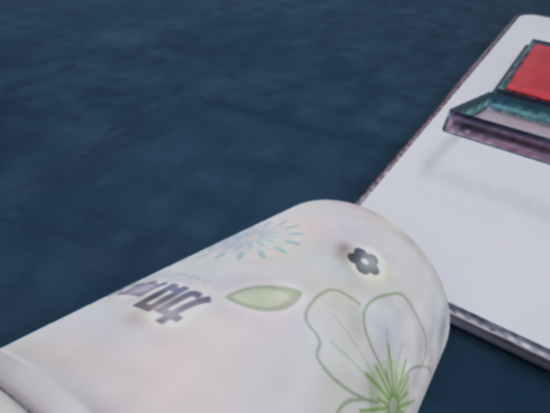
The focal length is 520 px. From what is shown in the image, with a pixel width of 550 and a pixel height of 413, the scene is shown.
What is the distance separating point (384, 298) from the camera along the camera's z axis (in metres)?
0.096

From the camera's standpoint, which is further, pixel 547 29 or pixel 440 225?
pixel 547 29

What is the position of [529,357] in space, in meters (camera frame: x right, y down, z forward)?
(0.070, 0.042, 0.149)

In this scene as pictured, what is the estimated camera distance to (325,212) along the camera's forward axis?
11.4 cm

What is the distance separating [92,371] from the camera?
0.204 ft

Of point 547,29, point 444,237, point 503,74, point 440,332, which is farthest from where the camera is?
point 547,29

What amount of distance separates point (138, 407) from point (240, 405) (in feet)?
0.043

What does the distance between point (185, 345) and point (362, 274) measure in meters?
0.040

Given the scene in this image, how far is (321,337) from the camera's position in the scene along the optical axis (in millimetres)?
80

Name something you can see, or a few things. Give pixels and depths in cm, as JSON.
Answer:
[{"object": "white paper cup", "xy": [235, 404], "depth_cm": 6.5}]

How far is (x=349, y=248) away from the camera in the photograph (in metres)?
0.101

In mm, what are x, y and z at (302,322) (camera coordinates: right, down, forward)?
(4, 18, 81)

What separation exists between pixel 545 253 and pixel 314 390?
13.6 cm

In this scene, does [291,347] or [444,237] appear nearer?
[291,347]

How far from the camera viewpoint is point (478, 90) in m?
0.273

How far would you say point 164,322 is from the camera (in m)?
0.073

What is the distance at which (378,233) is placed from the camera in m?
0.110
